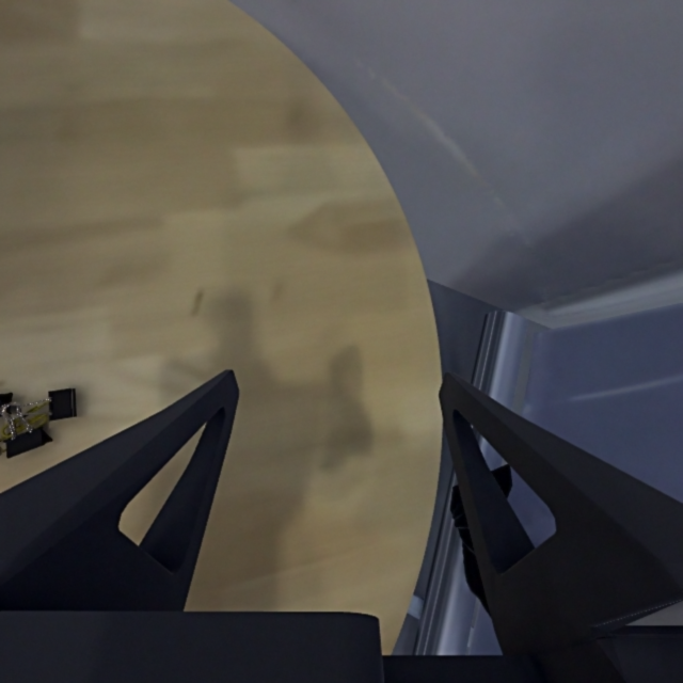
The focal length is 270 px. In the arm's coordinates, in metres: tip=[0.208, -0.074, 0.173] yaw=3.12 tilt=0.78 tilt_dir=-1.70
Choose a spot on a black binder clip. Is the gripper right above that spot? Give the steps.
Black binder clip: at (61, 410)
Where the gripper would land: (326, 380)
Offset right in the picture ≈ -0.171 m
Offset up in the picture ≈ -0.021 m
Picture right, in the arm's axes = (cos(yaw), sin(yaw)) = (cos(3.12), sin(3.12)) = (-1.000, 0.022)
Picture up, in the arm's axes = (-sin(yaw), cos(yaw)) = (-0.022, -1.000)
Move = offset right * picture right + offset up * picture up = -0.171 * (-1.000, 0.022) + (-0.021) * (-0.022, -1.000) = (0.171, 0.017) m
New position = tip + move = (0.208, -0.074) + (0.171, 0.017) = (0.379, -0.057) m
Length of the move = sqrt(0.171^2 + 0.017^2) = 0.172 m
Lined up (within 0.02 m)? 0.172 >= 0.02, so no
